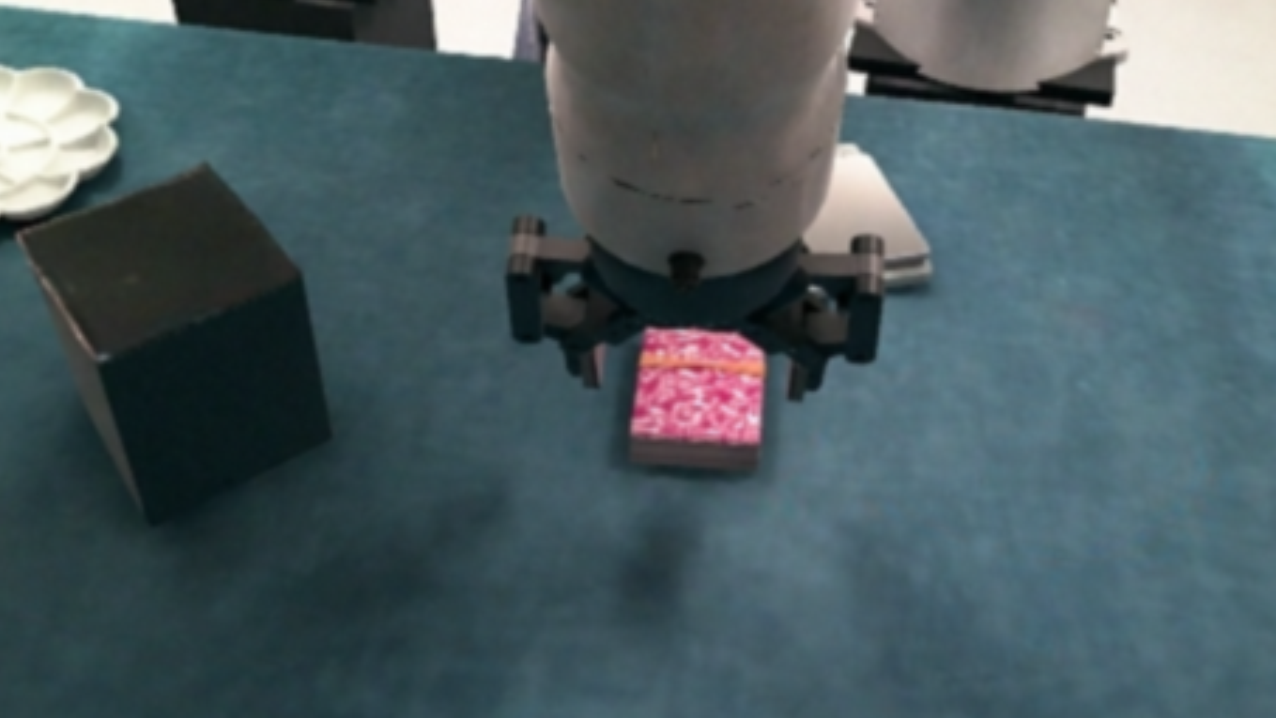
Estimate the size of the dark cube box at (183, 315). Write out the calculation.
Actual span ≈ 13.9 cm
Endpoints: (135, 192), (249, 481)
Span in the image = √((249 − 135)² + (481 − 192)²) = 311 px
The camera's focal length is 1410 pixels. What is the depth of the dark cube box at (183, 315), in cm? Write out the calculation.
Depth = focal length × actual span ÷ span in the image = 1410 × 13.9 ÷ 311 = 63.0 cm
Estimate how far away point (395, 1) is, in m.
1.054
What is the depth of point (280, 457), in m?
0.639
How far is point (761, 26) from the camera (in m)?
0.331
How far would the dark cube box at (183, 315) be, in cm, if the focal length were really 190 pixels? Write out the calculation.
Depth = focal length × actual span ÷ span in the image = 190 × 13.9 ÷ 311 = 8.5 cm
